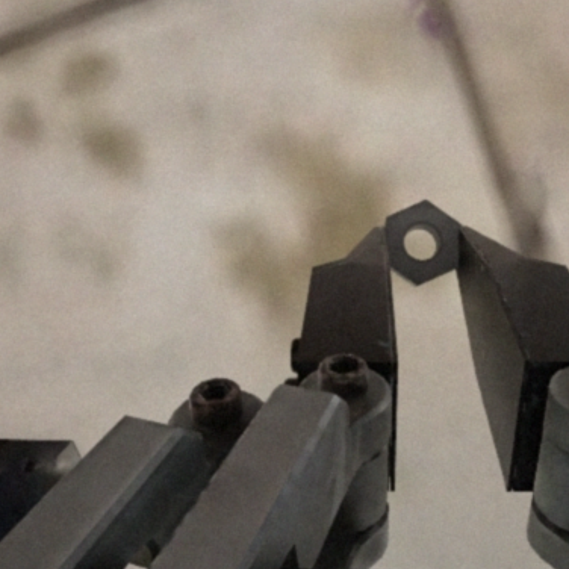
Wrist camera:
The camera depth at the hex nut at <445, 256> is 12.1 cm.
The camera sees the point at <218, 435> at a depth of 6.2 cm.
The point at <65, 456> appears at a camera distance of 20.7 cm.
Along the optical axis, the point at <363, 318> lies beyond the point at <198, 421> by 2.0 cm.
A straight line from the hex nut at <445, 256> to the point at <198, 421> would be 7.4 cm long.
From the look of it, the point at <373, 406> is 6.4 cm from the camera.
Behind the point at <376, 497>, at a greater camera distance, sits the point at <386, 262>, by 2.9 cm.
